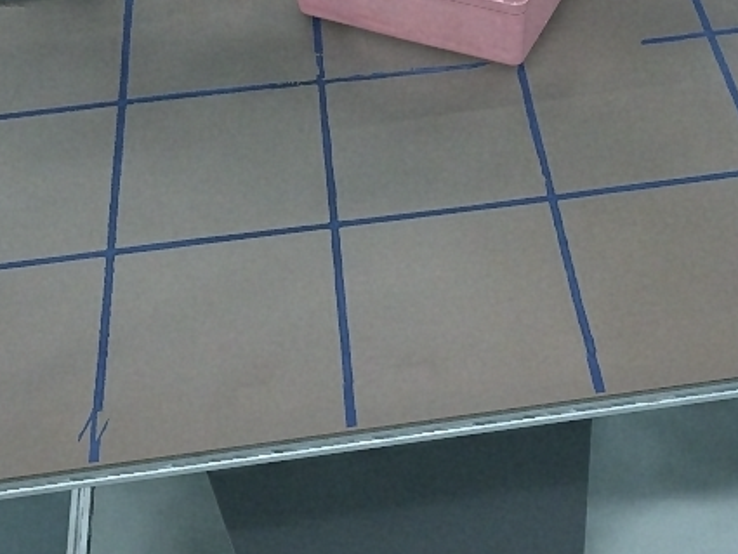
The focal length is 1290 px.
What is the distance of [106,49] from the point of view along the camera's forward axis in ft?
5.353

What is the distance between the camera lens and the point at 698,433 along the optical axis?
2.014 m

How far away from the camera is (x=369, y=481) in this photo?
1.582m

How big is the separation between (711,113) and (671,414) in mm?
716

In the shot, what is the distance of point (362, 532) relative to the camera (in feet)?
5.477

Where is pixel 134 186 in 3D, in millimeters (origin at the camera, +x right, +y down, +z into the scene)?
(-260, -102, 1468)

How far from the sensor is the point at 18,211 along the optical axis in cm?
146.0

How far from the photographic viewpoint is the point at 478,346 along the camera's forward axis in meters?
1.277

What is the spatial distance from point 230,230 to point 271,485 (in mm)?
338

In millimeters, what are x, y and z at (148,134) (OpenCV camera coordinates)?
(-255, -166, 1522)

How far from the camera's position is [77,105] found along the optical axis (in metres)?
1.567

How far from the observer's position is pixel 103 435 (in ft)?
4.111

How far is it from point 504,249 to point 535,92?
9.79 inches

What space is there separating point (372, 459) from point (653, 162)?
0.480 meters

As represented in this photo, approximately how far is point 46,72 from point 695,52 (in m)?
0.793

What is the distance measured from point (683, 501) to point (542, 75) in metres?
0.760

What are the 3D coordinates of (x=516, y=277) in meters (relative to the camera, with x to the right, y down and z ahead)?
(0.153, 0.000, 1.330)

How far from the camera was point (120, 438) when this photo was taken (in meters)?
1.249
